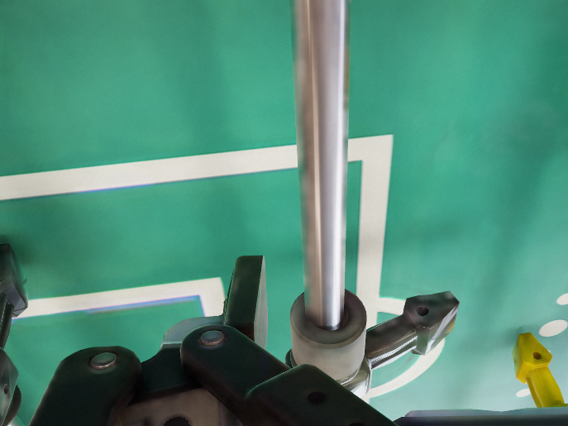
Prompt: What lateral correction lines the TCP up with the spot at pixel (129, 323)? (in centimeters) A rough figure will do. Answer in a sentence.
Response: The off-center distance of the spot at pixel (129, 323) from the gripper centerline is 13 cm to the left.

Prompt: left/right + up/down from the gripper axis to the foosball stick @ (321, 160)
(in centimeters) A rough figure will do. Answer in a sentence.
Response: Aligning the claw with the foosball stick @ (321, 160) in gripper coordinates takes 3 cm to the left and 2 cm up.

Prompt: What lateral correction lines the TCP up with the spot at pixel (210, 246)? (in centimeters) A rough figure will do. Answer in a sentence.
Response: The off-center distance of the spot at pixel (210, 246) from the gripper centerline is 8 cm to the left.

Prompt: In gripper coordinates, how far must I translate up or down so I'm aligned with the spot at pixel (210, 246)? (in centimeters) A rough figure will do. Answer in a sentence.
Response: The gripper's vertical error to the spot at pixel (210, 246), expressed in its own frame, is 6 cm down.

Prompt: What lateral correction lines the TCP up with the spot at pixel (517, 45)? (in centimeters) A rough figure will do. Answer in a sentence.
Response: The off-center distance of the spot at pixel (517, 45) from the gripper centerline is 6 cm to the right.

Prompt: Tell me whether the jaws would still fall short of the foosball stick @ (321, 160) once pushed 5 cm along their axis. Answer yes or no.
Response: No.

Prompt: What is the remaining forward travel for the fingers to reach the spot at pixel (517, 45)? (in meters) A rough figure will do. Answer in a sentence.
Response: The gripper's remaining advance to be level with the spot at pixel (517, 45) is 0.12 m.

